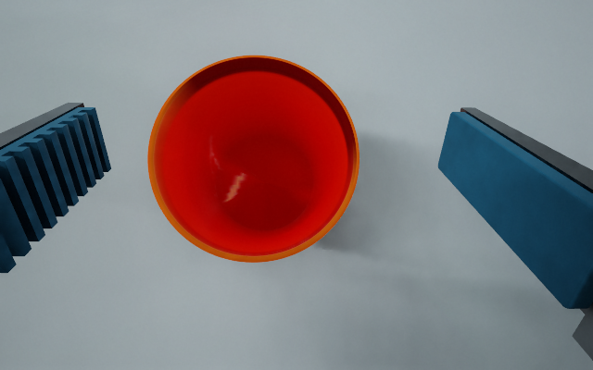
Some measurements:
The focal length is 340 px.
From the TCP, which is closer: the spot at pixel <285, 272> or the orange cup seen at <258, 119>?
Answer:
The orange cup seen at <258, 119>
how far left-right is the spot at pixel <79, 249> relative to the hand
Write numbers in words.
Answer:
Left eleven centimetres
For alignment with the spot at pixel <363, 151>, what lateral step should the arm take? Write numbers in words.
Answer:
Right five centimetres
How far forward until the jaws are level with the spot at pixel <363, 151>? Write numbers in words.
Answer:
Nine centimetres
Where does the spot at pixel <79, 249> lie vertically with respect to the gripper's line of approach, according to the wrist camera? Write numbers in words.
Answer:
Down eight centimetres
Please report the distance between the lens and the spot at pixel <79, 249>. Write numbers in words.
Answer:
Eighteen centimetres
